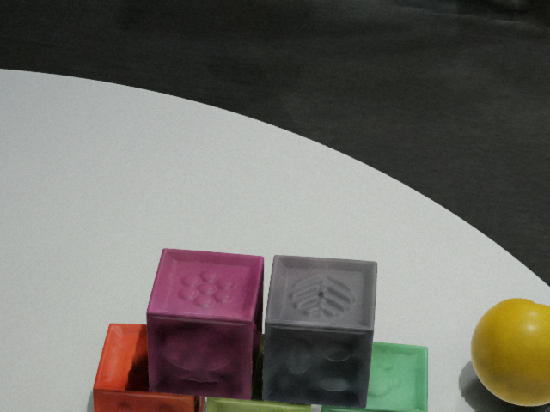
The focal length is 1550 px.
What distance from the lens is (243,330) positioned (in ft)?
2.510

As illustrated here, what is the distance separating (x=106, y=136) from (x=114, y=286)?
164 millimetres

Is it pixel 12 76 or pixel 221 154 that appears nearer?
pixel 221 154

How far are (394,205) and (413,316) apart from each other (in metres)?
0.112

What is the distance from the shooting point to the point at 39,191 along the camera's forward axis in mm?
1023

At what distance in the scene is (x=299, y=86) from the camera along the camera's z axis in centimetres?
254.1

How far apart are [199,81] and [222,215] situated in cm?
155.2

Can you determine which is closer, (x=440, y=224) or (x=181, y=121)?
(x=440, y=224)

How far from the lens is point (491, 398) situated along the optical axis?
2.867 feet

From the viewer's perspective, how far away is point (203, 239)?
0.986 m

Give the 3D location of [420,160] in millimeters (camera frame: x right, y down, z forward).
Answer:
(224, -71, 2378)

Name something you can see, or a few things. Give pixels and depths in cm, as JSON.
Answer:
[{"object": "gray block", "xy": [312, 334], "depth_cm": 76.5}, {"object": "pink block", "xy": [194, 336], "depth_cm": 76.9}]

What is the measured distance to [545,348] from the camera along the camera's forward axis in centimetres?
83.5

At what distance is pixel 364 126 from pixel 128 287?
1532 mm

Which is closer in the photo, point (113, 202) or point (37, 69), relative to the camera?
point (113, 202)

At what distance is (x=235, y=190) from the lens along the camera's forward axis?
3.376 ft

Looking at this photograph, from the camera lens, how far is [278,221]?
100.2cm

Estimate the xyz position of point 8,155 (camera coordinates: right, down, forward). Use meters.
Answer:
(-0.182, -0.034, 1.055)
